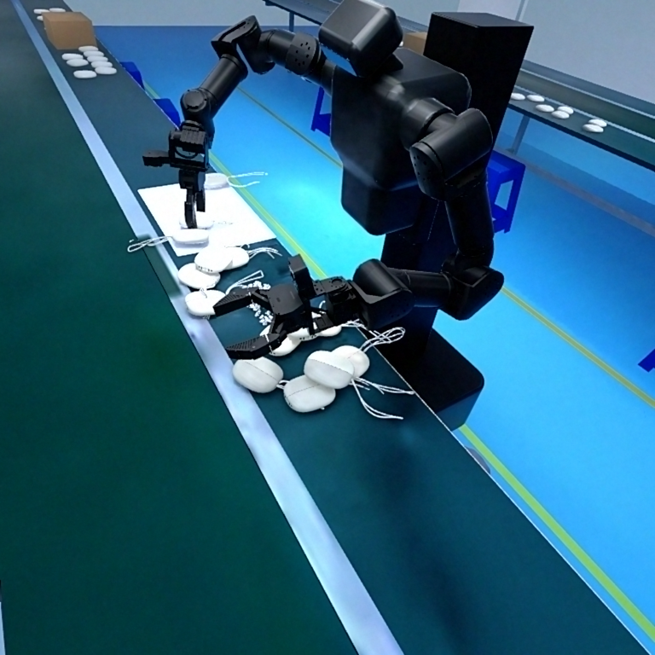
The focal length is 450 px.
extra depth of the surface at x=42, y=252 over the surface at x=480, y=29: 0.307 m.
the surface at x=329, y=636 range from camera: 0.634 m.
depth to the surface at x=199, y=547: 0.704 m.
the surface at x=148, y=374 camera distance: 0.943 m.
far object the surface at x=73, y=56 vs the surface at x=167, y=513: The surface at x=73, y=56.
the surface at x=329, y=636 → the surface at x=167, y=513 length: 0.310 m.
